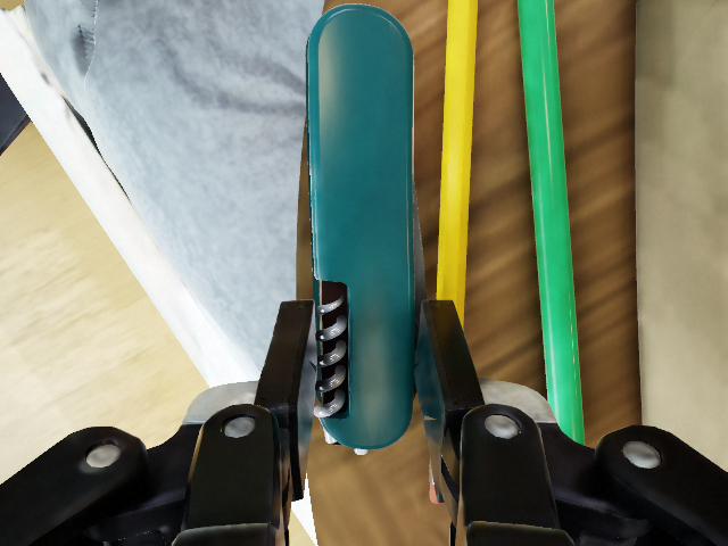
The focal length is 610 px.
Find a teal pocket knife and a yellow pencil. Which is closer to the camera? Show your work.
Teal pocket knife: at (371, 183), depth ≈ 12.1 cm
Yellow pencil: at (452, 120), depth ≈ 14.8 cm
Compare the depths: 12.1 < 14.8
Answer: teal pocket knife
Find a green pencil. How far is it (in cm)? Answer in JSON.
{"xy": [542, 152], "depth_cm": 15.0}
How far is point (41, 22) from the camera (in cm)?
63.6
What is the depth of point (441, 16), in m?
0.151
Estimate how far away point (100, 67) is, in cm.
61.5
